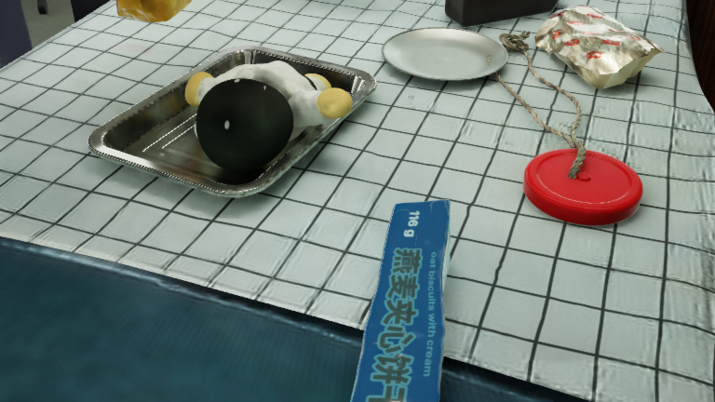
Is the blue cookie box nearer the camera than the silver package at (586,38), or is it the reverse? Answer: blue cookie box
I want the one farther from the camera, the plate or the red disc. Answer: plate
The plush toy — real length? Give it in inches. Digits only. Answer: 5.1
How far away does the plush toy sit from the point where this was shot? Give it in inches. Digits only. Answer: 24.4
